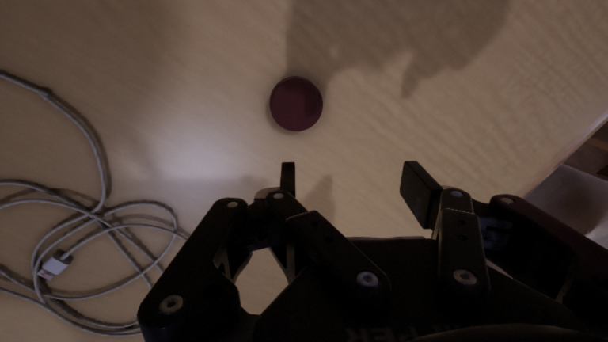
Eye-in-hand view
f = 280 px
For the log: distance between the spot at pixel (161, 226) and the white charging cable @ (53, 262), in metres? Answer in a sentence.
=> Going straight from the spot at pixel (161, 226) to the white charging cable @ (53, 262) covers 0.096 m.
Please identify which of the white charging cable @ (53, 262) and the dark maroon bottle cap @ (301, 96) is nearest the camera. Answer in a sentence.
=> Of the two, the white charging cable @ (53, 262) and the dark maroon bottle cap @ (301, 96), the one nearest the camera is the dark maroon bottle cap.
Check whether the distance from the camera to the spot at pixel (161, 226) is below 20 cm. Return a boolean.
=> false
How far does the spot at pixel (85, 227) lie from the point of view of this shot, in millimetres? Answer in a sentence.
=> The spot at pixel (85, 227) lies at roughly 247 mm from the camera.
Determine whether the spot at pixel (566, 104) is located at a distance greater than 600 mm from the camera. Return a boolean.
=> false
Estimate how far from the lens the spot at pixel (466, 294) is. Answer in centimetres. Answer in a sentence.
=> The distance between the lens and the spot at pixel (466, 294) is 6.9 cm.
